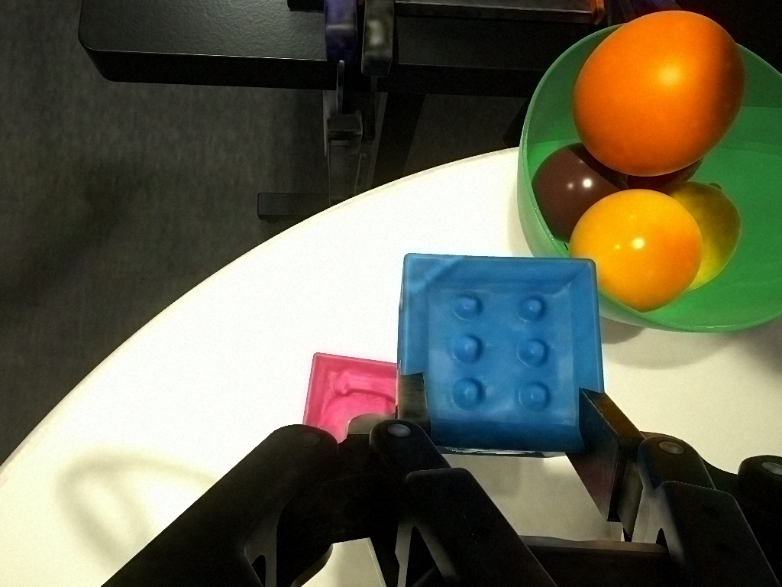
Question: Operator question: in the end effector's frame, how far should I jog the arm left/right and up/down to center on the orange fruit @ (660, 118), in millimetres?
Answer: 82 to the right, 84 up

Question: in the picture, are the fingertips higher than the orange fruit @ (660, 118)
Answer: no

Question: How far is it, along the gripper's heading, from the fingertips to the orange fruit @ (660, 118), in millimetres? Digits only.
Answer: 92

